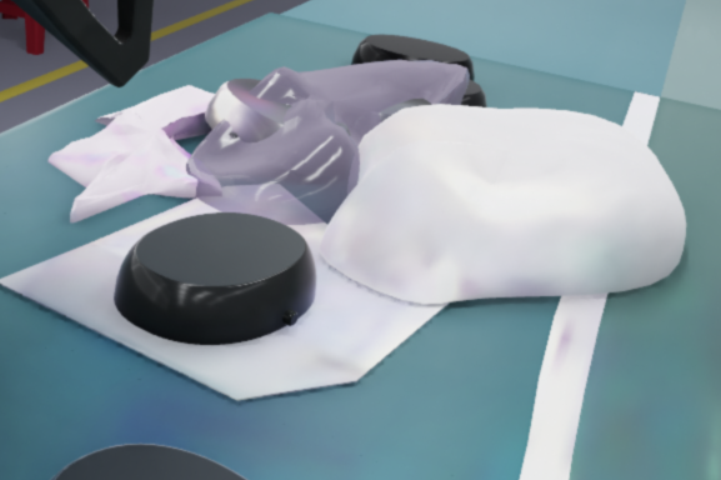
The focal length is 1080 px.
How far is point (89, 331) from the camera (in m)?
0.435
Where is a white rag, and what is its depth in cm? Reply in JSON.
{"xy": [128, 168], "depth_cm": 57.0}
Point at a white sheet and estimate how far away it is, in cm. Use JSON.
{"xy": [253, 368], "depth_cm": 42.2}
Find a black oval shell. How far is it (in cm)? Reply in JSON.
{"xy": [255, 298], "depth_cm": 43.4}
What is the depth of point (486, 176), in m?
0.539
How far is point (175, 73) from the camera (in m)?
0.775
